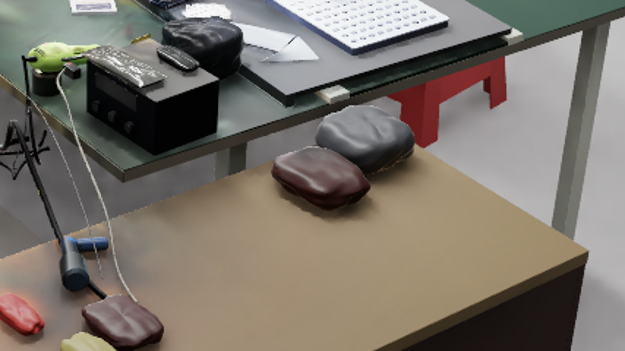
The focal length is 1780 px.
[request] Along the viewing direction, how far away is the dark reddish-brown bag at (321, 183)? In cm, please. Digits only.
[reply] 296
[request] Distance of the grey bag at (382, 132) from camera < 600 cm?
[reply] Yes
[request] depth from camera for the white tray at (286, 3)
In cm, please. Digits only.
[reply] 339
[request] From where the camera stands, is the spot at (292, 9) or the bench power supply at (157, 108) closer?
[reply] bench power supply at (157, 108)
[request] The spot at (189, 281): less than 100 cm from camera?
[reply] No
[request] Quick one: depth of the spot at (170, 72)? In cm, please. Digits only.
[reply] 300
[request] Estimate depth: the spot at (215, 231). In cm, please. Digits only.
[reply] 290
